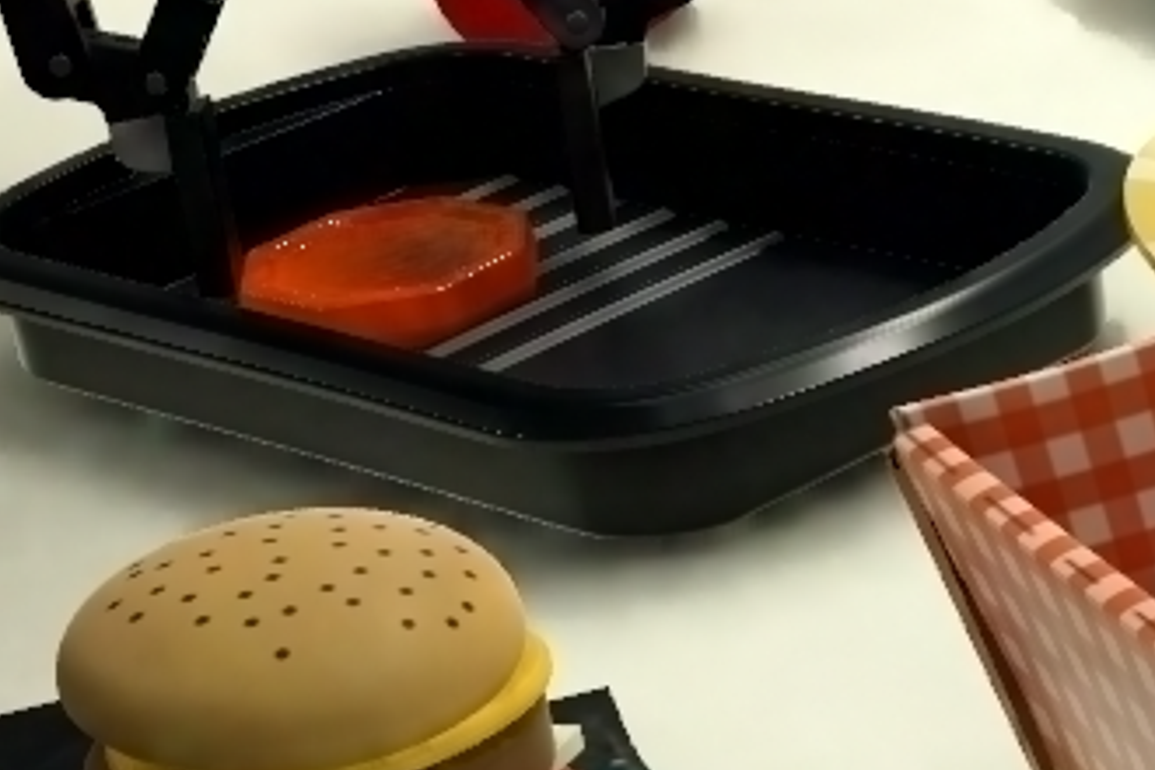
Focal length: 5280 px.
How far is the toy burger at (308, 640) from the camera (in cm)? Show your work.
Real size ≈ 6.7 cm
Edges: (56, 682), (520, 605)
Apparent size = sqrt((520 - 56)^2 + (682 - 605)^2) = 470 px
Distance = focal length * real size / apparent size = 5280 * 6.7 / 470 = 75.3 cm
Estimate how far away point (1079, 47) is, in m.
1.185
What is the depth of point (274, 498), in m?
0.985
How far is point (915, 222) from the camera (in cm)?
105.1
